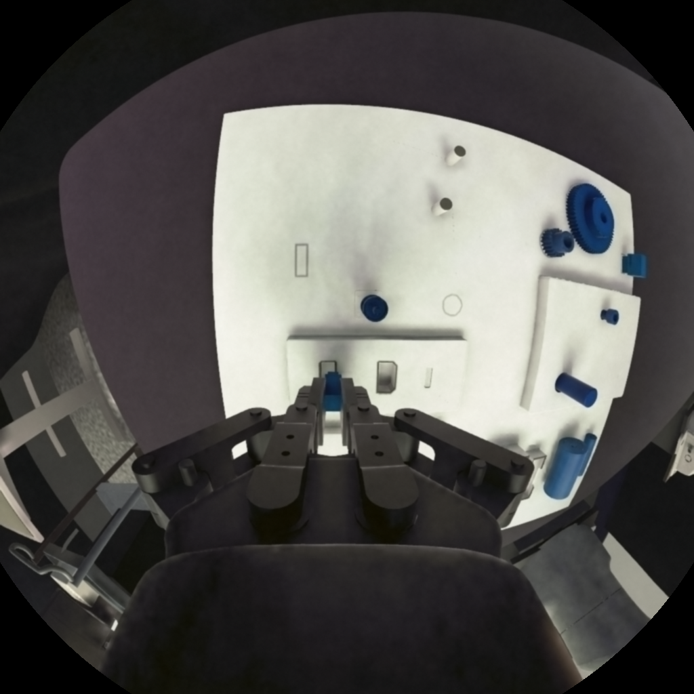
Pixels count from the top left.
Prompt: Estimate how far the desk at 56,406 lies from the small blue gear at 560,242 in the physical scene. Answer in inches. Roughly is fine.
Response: 61 inches

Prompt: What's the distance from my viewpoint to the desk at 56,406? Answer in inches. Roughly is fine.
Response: 29 inches

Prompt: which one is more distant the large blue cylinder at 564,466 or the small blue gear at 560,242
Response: The large blue cylinder

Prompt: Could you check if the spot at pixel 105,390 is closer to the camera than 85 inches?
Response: Yes

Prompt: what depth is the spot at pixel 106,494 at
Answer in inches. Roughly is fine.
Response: 28 inches

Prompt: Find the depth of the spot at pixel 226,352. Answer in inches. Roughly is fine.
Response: 7 inches

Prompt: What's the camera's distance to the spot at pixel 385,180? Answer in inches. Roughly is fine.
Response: 6 inches

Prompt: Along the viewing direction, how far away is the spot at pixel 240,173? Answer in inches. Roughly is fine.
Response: 6 inches

